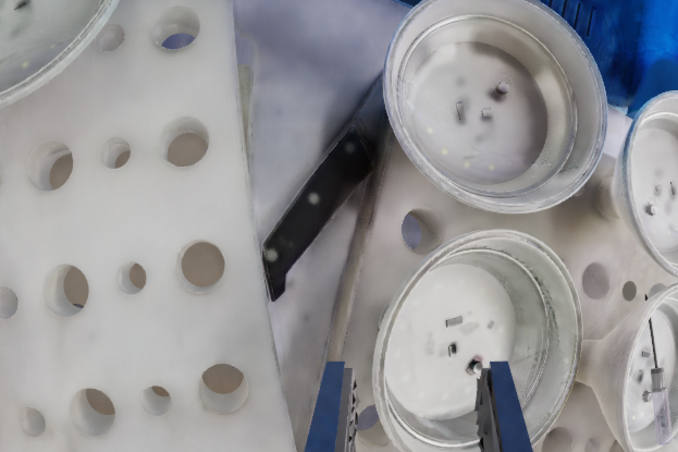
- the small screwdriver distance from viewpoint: 30.0 cm.
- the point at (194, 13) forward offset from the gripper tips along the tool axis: 18.4 cm.
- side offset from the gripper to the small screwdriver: Right: 15.9 cm.
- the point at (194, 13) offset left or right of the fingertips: Left: 11.3 cm.
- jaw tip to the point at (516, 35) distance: 21.6 cm.
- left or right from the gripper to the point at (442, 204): Right.
